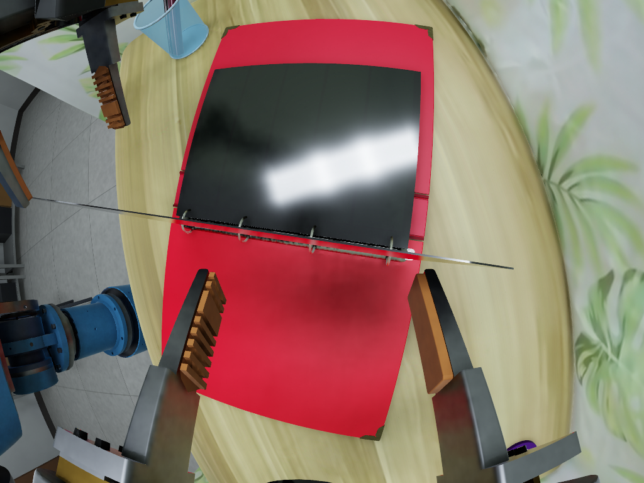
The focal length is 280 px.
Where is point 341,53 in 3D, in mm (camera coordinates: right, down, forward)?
(26, -250, 315)

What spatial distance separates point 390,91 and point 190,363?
32.6 centimetres

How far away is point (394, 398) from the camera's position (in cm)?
29.2

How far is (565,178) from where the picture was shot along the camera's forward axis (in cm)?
22.0

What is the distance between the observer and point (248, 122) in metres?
0.315

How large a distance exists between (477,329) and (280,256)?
247mm

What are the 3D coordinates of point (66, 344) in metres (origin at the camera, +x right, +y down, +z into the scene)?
(-0.420, 0.169, 0.301)

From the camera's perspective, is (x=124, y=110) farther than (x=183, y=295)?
No

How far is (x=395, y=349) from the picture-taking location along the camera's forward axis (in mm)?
291

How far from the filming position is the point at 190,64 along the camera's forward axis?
36.0 centimetres

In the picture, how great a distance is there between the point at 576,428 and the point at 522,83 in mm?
499

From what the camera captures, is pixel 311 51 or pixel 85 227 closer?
pixel 311 51

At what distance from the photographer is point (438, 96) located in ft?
0.973

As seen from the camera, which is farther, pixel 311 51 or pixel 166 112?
pixel 166 112

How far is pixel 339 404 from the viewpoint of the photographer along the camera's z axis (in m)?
0.298

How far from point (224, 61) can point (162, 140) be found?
15.3 centimetres

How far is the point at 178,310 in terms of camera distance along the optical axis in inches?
13.30
